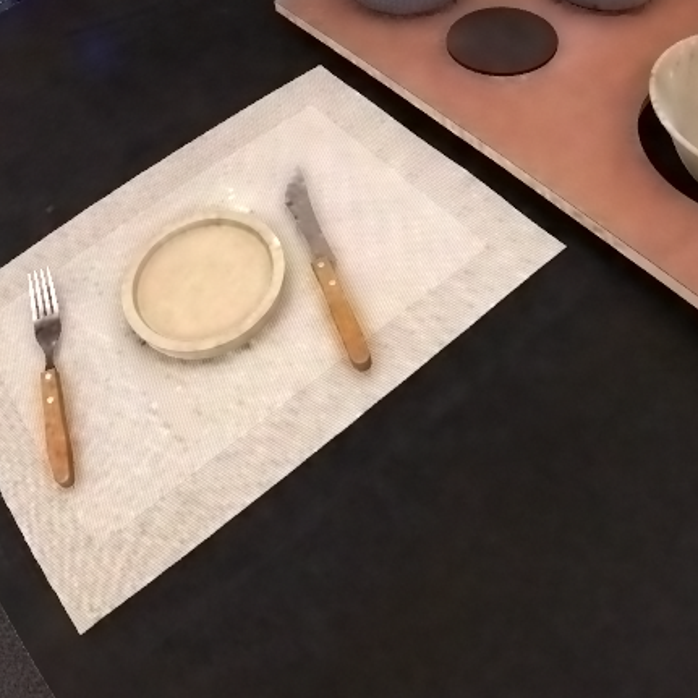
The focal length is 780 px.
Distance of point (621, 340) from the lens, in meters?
0.513 m
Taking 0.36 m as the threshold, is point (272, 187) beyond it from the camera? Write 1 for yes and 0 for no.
1
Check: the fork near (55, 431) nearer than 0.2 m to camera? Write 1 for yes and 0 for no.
0
